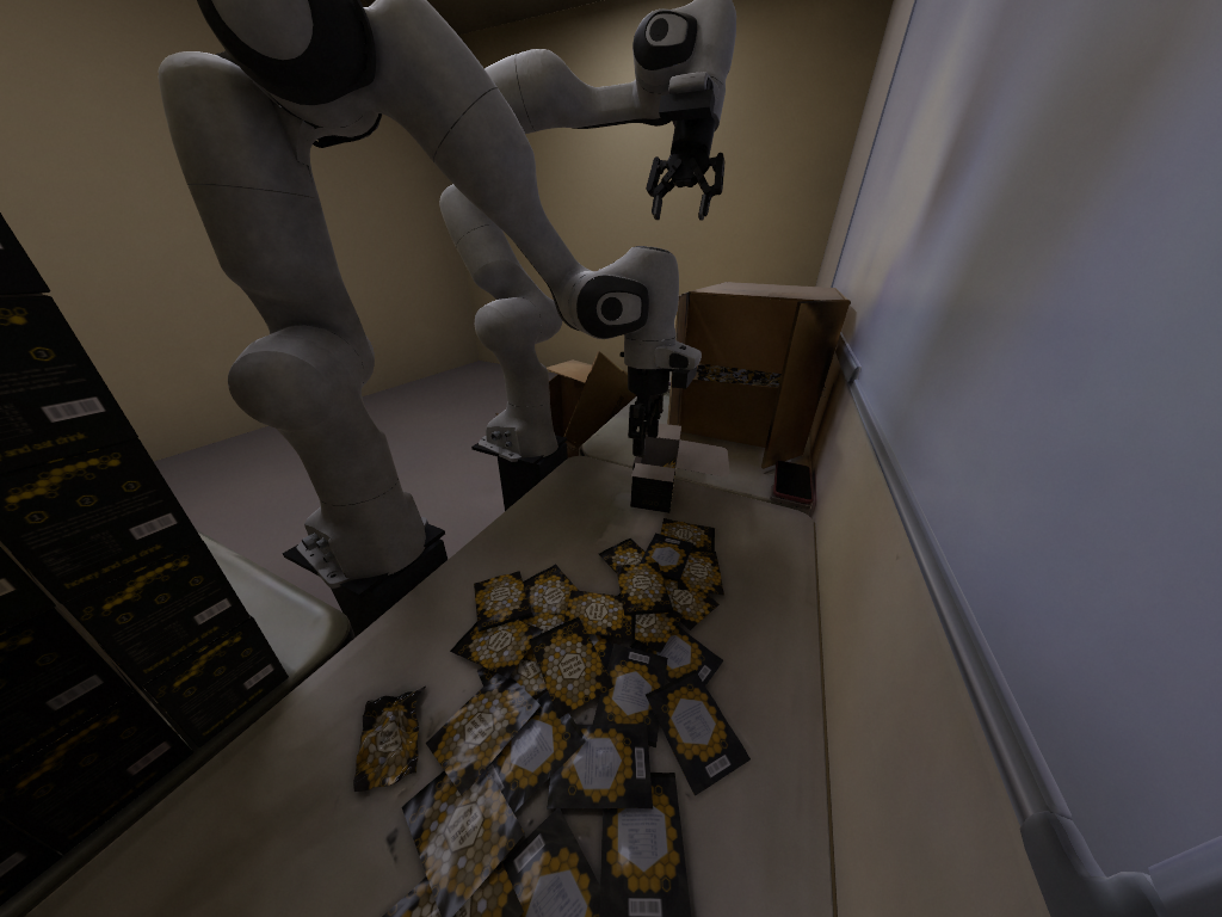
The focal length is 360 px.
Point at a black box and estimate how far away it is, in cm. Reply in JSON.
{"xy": [176, 605], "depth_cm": 35.4}
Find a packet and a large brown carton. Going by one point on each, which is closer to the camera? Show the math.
Packet: pixel (510, 596), depth: about 56.9 cm
Large brown carton: pixel (792, 346), depth: about 78.7 cm
Comparison: 56.9 < 78.7
Answer: packet
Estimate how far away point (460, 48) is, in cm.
37.6
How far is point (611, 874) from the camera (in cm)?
32.0
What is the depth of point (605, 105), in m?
0.760
